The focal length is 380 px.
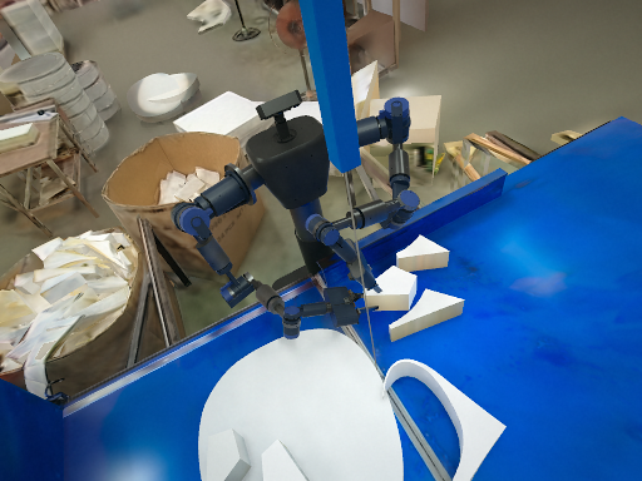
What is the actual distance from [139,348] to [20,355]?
593 mm

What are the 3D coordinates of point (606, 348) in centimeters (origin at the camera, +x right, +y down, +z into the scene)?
(100.7, 38.3, 134.6)

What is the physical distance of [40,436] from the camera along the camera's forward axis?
137.1cm

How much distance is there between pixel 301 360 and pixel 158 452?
0.61 metres

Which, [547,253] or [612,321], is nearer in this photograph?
[612,321]

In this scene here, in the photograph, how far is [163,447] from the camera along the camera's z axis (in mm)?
1387

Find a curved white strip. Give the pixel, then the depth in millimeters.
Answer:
(469, 432), 1153 millimeters

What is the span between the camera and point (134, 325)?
2.06m

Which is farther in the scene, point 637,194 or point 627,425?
point 637,194

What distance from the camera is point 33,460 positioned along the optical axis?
1287mm

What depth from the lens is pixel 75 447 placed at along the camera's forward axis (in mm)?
1442

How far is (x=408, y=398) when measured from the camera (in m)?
1.35

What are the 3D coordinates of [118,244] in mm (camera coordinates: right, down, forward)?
(-1289, 28, 2428)

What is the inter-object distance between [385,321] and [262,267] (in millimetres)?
1577

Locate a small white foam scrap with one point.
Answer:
(230, 460)

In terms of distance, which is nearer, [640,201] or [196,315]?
[640,201]

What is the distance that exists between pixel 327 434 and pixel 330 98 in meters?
1.06

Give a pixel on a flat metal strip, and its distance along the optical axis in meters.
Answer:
[238, 321], 1.683 meters

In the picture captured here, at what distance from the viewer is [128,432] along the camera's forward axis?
56.89 inches

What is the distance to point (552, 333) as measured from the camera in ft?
4.63
